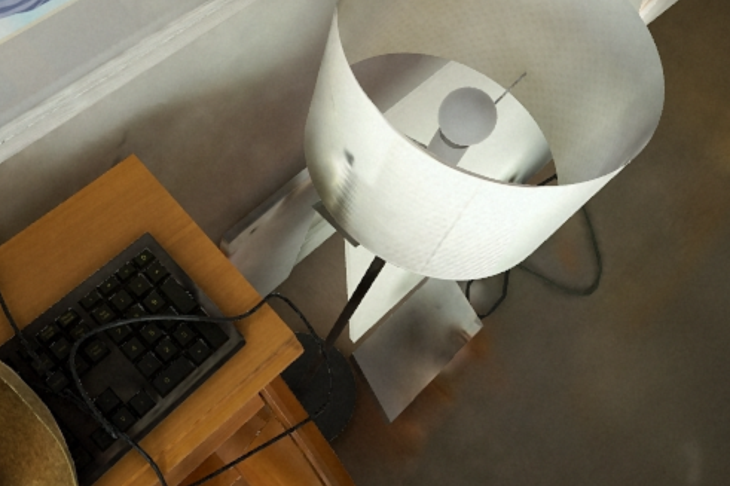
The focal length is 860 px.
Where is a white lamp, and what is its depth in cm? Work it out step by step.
Position in the image: (538, 12)
Edge pixels: (322, 55), (517, 262)
Size in the image = sqrt((517 - 322)**2 + (262 - 55)**2) = 284 px
Actual size ~ 29.7 cm
Distance = focal length * actual size / size in the image = 860 * 29.7 / 284 = 89.9 cm
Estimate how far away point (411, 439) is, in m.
1.88
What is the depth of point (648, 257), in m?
2.19
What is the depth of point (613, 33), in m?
0.91
